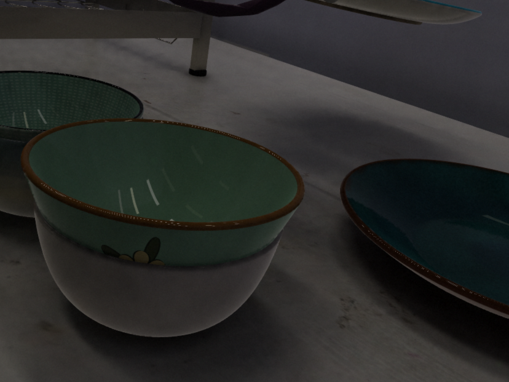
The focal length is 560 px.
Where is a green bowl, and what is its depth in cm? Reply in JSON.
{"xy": [156, 170], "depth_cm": 29.3}
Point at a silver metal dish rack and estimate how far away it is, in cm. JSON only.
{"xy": [117, 23], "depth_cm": 60.3}
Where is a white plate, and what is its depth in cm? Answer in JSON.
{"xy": [394, 6], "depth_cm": 42.4}
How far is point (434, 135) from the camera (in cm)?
61.3
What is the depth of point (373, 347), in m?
0.26
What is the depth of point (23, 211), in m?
0.30
